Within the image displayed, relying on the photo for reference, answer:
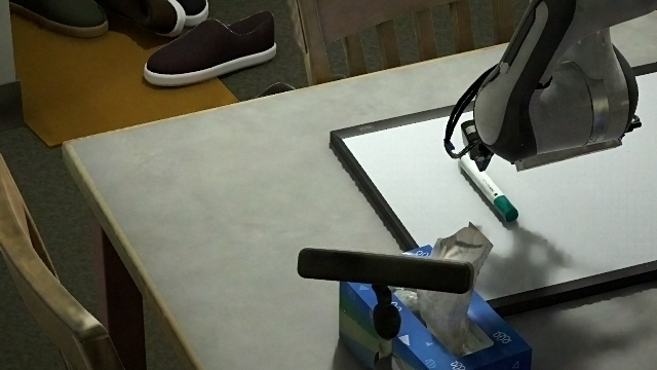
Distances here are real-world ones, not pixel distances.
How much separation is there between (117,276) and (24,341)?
859 millimetres

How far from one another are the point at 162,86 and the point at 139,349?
57.55 inches

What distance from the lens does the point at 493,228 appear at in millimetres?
2880

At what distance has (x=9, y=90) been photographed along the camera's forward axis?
4.451 meters

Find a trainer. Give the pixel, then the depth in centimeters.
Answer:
[246,42], 465.2 centimeters

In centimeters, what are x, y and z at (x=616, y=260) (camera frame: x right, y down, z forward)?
(34.9, 9.2, 282.2)

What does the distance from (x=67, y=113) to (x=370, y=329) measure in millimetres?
1998

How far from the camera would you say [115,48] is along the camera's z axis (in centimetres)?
473.3

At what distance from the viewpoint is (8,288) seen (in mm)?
4073

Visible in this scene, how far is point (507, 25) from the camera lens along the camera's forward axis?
3.356 m

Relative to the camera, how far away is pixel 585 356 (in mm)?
2691

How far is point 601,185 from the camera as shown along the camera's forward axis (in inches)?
116.37

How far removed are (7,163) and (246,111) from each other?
53.65 inches

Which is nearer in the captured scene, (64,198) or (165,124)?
(165,124)

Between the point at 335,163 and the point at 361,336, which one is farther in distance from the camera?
the point at 335,163

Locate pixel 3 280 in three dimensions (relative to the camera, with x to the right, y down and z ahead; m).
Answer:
(-0.572, 0.167, 4.093)

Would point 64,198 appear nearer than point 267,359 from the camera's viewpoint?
No

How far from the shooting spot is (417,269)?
226.3 cm
